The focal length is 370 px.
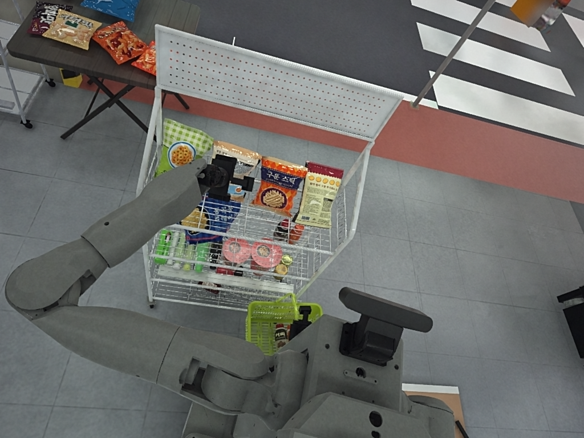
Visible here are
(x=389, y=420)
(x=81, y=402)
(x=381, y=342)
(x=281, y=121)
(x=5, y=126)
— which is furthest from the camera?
(x=281, y=121)

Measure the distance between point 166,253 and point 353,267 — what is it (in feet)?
4.065

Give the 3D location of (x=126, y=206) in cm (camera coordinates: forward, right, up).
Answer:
(82.9, -37.4, 2.9)

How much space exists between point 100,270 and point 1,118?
212.4cm

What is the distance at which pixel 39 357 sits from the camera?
5.568ft

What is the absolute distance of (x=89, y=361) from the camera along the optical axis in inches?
68.66

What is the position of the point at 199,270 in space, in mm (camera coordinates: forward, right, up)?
(1694, -425, -235)

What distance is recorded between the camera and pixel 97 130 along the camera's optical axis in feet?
7.850

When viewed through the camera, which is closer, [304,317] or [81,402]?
[304,317]

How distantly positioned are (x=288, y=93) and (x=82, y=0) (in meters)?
1.589

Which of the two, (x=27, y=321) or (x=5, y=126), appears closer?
(x=27, y=321)

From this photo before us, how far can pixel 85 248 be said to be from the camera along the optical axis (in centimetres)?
76.0

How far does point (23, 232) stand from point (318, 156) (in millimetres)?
1941

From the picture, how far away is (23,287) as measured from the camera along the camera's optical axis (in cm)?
68.6

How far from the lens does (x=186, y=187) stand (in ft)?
2.871

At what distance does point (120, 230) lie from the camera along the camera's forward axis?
0.792 meters

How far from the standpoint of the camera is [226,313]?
2.038 m
